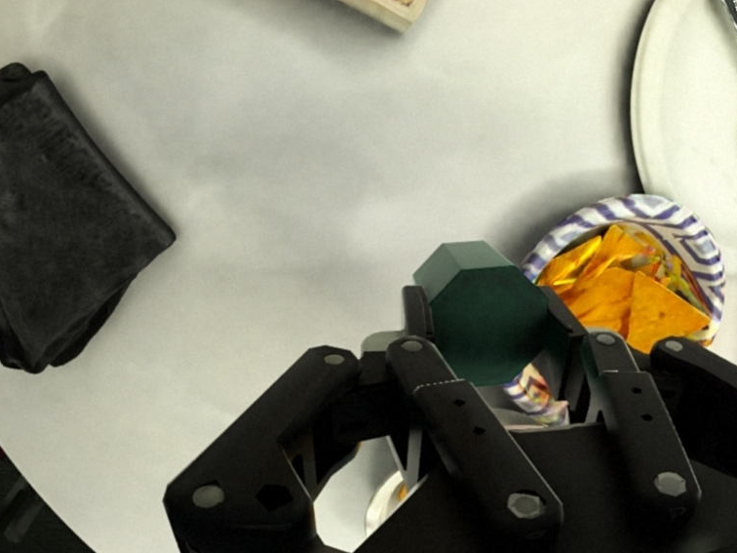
With respect to the fingers, the black towel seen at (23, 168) is located on the left.
The approach-axis offset between the TCP and the corn chip seen at (606, 256) is 10.5 cm.
Measured against the claw, the corn chip seen at (606, 256) lies right.
Moving straight along its axis, the tool tip reaches the level of the black towel after 8.3 cm.
In the camera picture, the jaws need to travel toward the black towel by going up.
